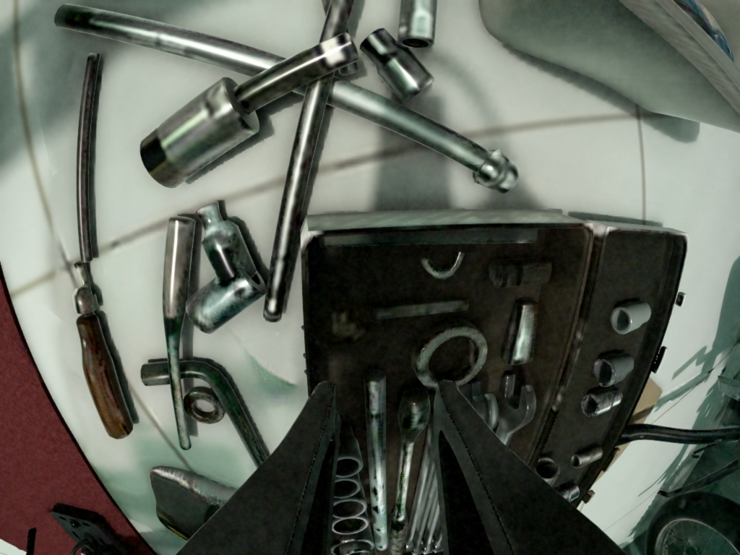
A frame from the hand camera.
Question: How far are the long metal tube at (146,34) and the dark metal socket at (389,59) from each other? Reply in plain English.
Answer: The actual distance between the long metal tube at (146,34) and the dark metal socket at (389,59) is close to 12.6 centimeters.

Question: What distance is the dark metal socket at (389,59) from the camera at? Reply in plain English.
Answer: The range from the camera to the dark metal socket at (389,59) is 14.7 centimeters.

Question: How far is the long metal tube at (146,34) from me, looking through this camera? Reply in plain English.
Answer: Measured from the camera, the long metal tube at (146,34) is 11.9 centimeters away.

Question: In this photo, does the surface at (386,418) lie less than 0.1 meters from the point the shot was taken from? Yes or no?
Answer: no

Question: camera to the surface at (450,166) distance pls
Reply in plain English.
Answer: The estimated depth of the surface at (450,166) from the camera is 19.1 centimeters.

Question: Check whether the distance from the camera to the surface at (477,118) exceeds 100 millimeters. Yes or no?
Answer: yes

